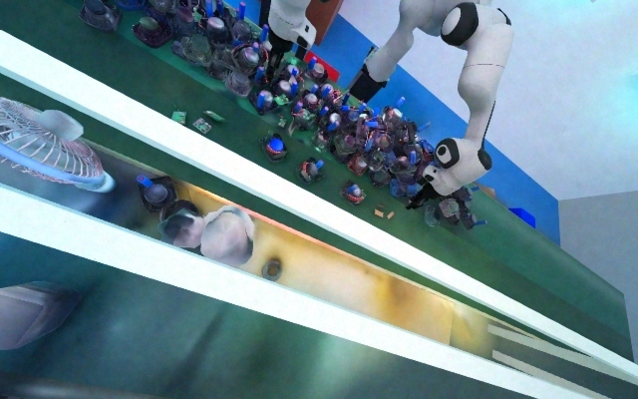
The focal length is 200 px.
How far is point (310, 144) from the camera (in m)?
0.891
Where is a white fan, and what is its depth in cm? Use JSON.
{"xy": [58, 139], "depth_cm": 44.4}
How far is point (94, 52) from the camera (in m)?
0.652
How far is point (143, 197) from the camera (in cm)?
62.7
